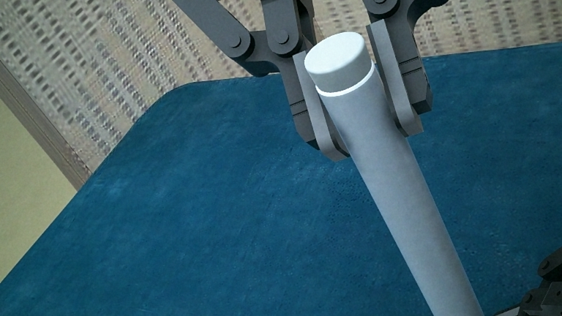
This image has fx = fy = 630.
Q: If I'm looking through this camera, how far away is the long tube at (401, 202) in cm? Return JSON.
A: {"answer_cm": 23.2}
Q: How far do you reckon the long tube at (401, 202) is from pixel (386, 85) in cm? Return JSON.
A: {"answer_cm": 4.6}
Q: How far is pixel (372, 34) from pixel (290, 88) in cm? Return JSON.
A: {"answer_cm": 3.5}
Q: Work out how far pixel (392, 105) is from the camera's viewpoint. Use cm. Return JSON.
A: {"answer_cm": 20.9}
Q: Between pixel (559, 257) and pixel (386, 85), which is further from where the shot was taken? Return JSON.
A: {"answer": "pixel (559, 257)"}
